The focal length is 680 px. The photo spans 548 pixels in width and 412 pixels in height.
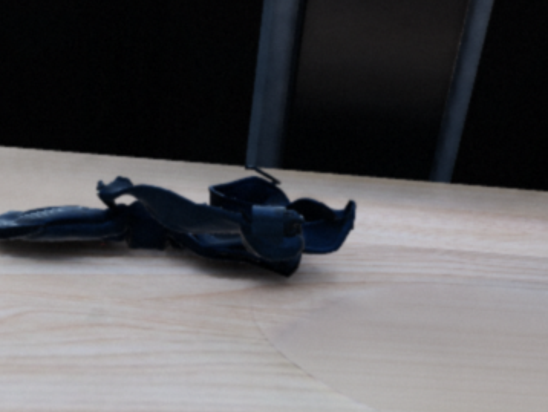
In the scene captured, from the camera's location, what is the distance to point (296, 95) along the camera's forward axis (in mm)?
654

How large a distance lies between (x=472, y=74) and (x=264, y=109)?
0.206m

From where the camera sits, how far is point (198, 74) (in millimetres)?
2205

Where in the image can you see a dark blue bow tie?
(267, 233)

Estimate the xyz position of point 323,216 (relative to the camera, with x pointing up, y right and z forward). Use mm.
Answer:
(-4, 20, 270)

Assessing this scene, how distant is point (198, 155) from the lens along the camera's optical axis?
2.264 metres

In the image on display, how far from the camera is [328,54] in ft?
2.095

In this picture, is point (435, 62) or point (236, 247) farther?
point (435, 62)

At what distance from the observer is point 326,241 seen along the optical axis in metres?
0.243

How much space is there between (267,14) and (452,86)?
0.198 metres

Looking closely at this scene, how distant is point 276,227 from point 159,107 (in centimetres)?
201.6

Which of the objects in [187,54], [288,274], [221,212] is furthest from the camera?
[187,54]

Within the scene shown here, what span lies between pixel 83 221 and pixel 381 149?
1.583 feet

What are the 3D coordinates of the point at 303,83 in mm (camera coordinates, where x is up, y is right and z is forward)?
(117, 28, 647)

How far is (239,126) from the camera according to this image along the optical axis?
2.277m

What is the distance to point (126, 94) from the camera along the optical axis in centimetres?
216.4

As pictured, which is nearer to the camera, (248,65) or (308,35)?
(308,35)

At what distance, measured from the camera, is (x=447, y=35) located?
0.642 metres
